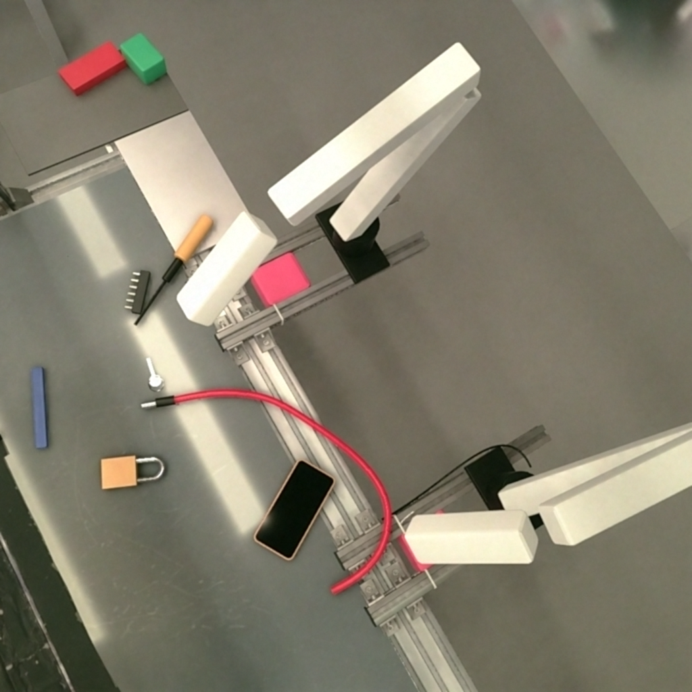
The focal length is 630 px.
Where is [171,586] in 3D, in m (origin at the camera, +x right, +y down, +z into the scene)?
(-0.268, 0.370, 0.965)

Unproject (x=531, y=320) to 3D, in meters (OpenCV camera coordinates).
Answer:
(0.583, -0.080, 1.974)

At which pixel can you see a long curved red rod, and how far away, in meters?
[351, 580], 0.980 meters

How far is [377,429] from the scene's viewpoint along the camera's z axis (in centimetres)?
183.1

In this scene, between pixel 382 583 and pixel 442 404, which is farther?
pixel 442 404

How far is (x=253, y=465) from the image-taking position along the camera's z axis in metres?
1.023

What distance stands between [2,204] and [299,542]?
2.448 feet

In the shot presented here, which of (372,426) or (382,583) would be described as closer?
(382,583)

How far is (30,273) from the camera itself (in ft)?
3.437

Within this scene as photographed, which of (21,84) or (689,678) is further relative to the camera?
(21,84)

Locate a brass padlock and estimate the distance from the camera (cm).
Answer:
[117, 470], 97.8 cm

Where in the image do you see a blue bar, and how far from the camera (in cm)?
(38, 415), 98.7 cm

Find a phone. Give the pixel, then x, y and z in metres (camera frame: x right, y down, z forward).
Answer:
(304,501), at (-0.067, 0.251, 1.012)

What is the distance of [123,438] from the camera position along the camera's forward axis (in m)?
1.006

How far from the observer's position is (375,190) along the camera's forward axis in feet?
3.018

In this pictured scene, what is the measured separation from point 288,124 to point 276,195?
4.540 ft

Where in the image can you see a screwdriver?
[191,239]

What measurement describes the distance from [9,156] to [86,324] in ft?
3.756

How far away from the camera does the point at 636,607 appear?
1810mm

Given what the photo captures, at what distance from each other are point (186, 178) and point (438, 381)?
3.394ft

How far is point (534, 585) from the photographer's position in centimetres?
178.6

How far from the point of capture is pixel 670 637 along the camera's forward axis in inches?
70.96

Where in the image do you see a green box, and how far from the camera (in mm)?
(149, 59), 1122 mm
